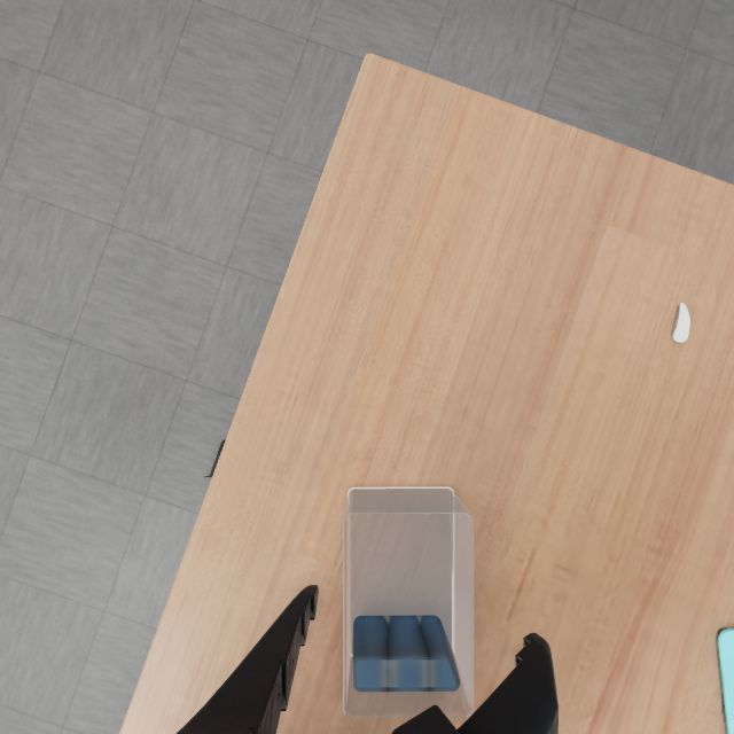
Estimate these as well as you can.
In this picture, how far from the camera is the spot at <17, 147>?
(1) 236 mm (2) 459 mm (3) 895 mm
(3)

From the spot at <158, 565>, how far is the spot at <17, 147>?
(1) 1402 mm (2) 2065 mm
(1)

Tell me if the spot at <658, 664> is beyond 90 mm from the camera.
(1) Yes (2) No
(1)

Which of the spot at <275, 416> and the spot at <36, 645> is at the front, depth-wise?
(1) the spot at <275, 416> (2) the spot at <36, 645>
(1)

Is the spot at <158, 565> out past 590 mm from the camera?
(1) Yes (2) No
(1)

